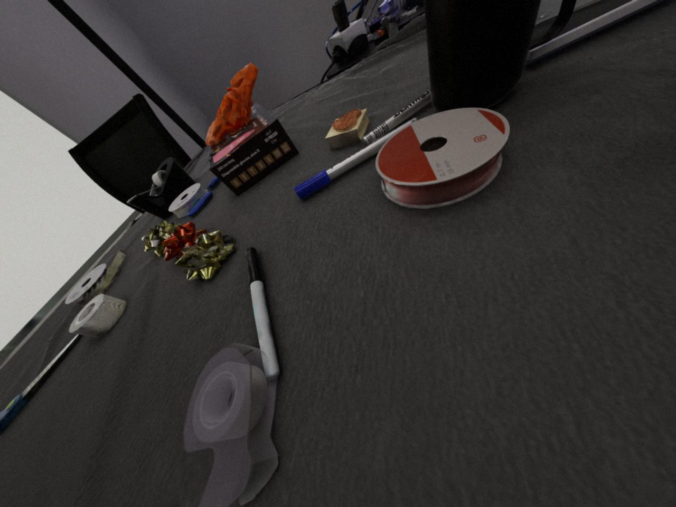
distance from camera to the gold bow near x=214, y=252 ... 23 centimetres
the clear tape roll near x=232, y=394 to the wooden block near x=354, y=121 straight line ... 31 centimetres
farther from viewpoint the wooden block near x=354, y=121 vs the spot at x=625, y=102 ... the wooden block near x=354, y=121
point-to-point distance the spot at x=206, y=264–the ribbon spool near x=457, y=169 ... 28 centimetres
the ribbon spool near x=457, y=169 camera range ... 14 centimetres
